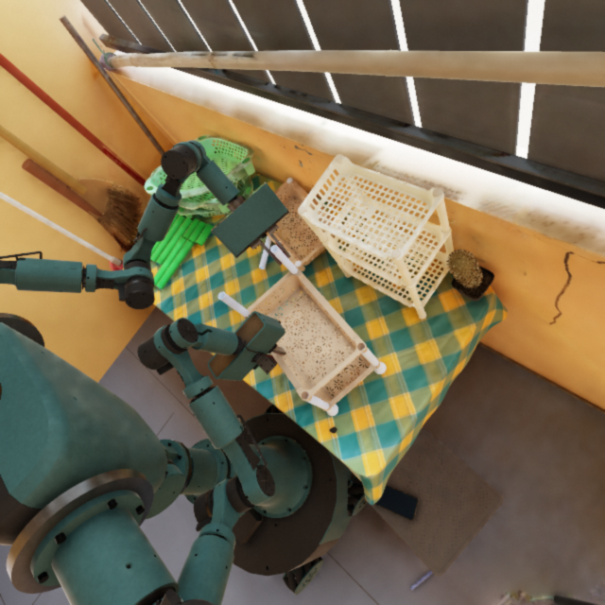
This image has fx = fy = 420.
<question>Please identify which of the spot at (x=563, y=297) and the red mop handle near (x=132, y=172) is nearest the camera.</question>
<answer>The spot at (x=563, y=297).</answer>
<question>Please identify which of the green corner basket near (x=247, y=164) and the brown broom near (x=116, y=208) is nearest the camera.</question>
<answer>The green corner basket.</answer>
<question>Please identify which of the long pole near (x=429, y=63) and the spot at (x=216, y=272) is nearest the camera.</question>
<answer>The long pole near (x=429, y=63).</answer>
